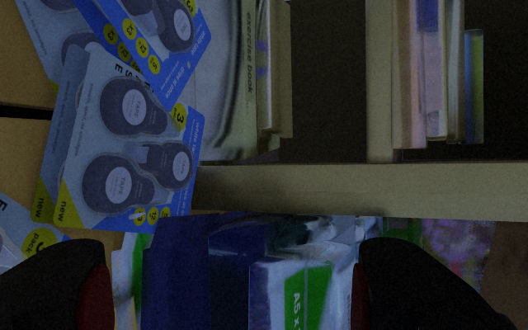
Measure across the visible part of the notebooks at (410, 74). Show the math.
Physical span: about 2.7 cm
Opposite edges: (392, 74), (423, 74)
Span in pixels = 423 - 392 = 31 px
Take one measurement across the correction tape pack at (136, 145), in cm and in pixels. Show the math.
Physical span: about 11.7 cm
Opposite edges: (117, 230), (150, 86)
Span in pixels = sqrt((150 - 117)^2 + (230 - 86)^2) = 148 px
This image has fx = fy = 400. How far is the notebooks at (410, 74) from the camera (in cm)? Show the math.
Depth = focal length * physical span / span in pixels = 400 * 2.7 / 31 = 34.8 cm
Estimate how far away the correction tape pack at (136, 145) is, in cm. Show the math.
Depth = focal length * physical span / span in pixels = 400 * 11.7 / 148 = 31.6 cm
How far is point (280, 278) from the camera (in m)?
0.32
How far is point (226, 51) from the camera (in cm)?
42.9
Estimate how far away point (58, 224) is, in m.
0.26
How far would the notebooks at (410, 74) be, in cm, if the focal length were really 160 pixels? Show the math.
Depth = focal length * physical span / span in pixels = 160 * 2.7 / 31 = 13.9 cm
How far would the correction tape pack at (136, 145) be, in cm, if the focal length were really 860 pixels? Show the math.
Depth = focal length * physical span / span in pixels = 860 * 11.7 / 148 = 68.0 cm
